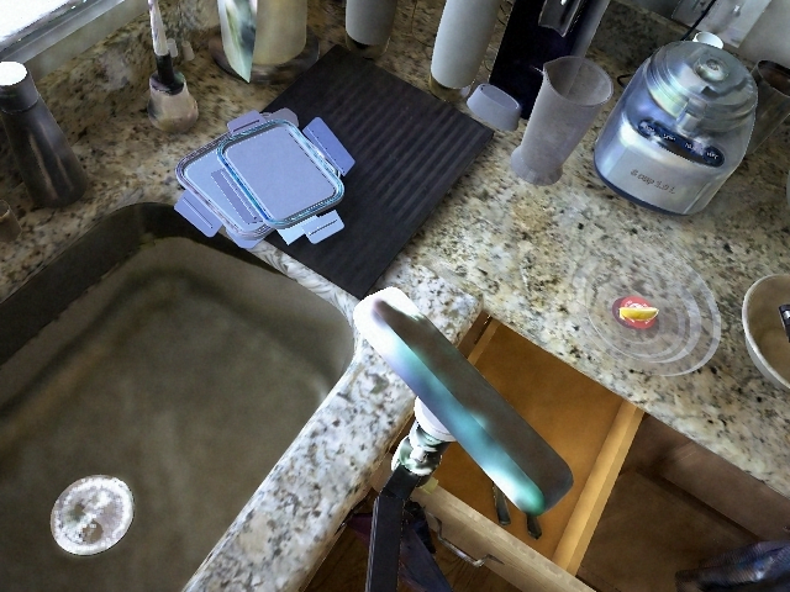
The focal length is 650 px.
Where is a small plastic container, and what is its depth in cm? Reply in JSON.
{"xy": [483, 101], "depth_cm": 108.7}
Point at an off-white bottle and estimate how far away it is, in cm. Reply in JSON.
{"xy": [474, 28], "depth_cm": 98.4}
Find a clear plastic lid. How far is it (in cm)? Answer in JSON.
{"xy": [657, 279], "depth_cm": 96.6}
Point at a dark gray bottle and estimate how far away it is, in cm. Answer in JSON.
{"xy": [30, 136], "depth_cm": 78.8}
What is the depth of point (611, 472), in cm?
90.3
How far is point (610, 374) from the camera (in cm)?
89.2
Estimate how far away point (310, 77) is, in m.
1.071
